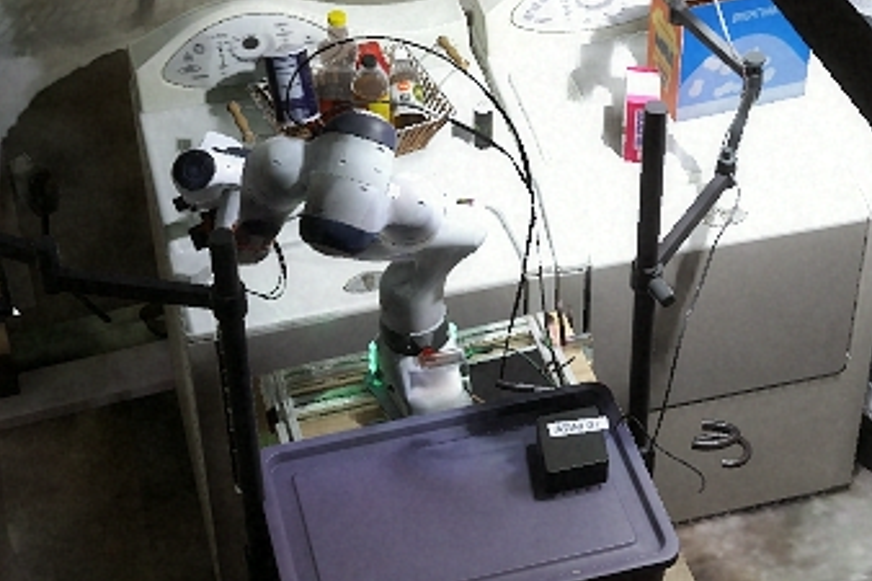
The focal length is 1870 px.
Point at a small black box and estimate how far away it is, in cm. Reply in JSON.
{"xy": [563, 448], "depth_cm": 291.0}
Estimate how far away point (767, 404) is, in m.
3.850
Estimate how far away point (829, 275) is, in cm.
364.6
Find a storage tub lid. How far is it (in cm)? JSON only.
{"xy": [416, 530], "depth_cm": 284.3}
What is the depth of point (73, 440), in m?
4.195
